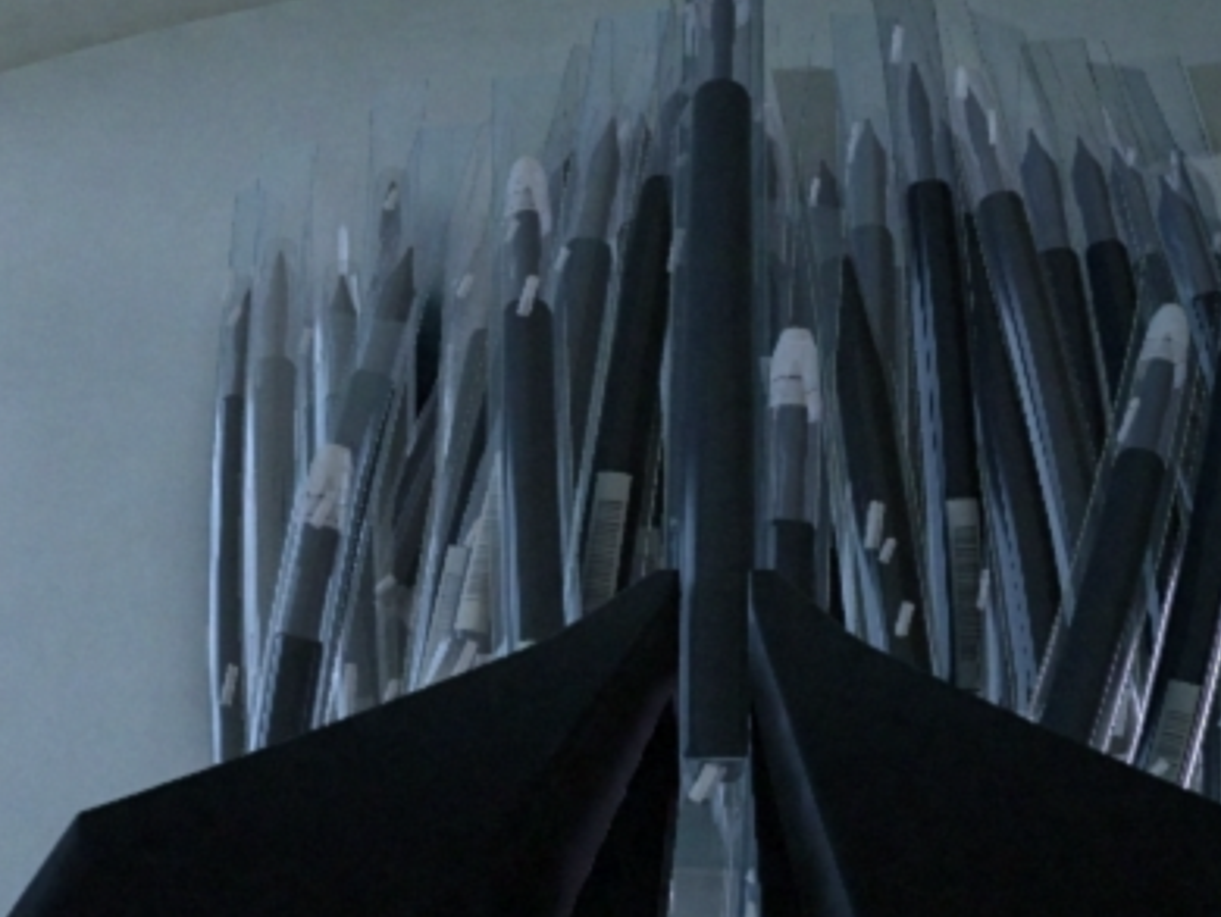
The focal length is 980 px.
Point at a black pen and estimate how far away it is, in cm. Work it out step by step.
Location: (731, 367)
Opposite edges: (666, 361), (770, 361)
Apparent size = 770 - 666 = 104 px
Actual size ≈ 1.3 cm
Depth = focal length · actual size / apparent size = 980 · 1.3 / 104 = 12.2 cm
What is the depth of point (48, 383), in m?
0.19
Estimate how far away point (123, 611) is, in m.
0.17
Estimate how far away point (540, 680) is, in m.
0.06
